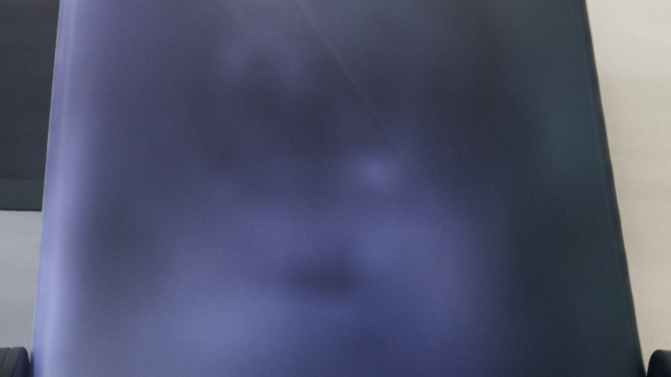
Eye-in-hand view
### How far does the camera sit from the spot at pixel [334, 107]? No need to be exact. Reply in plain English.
The spot at pixel [334, 107] has a depth from the camera of 15 centimeters.

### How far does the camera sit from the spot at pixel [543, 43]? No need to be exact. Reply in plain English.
The spot at pixel [543, 43] has a depth from the camera of 16 centimeters.

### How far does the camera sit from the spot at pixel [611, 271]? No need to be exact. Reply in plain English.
The spot at pixel [611, 271] has a depth from the camera of 15 centimeters.

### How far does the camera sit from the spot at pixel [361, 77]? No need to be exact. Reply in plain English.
The spot at pixel [361, 77] has a depth from the camera of 16 centimeters.

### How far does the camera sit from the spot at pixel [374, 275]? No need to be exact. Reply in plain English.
The spot at pixel [374, 275] has a depth from the camera of 14 centimeters.

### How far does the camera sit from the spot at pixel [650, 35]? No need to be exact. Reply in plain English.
The spot at pixel [650, 35] has a depth from the camera of 23 centimeters.

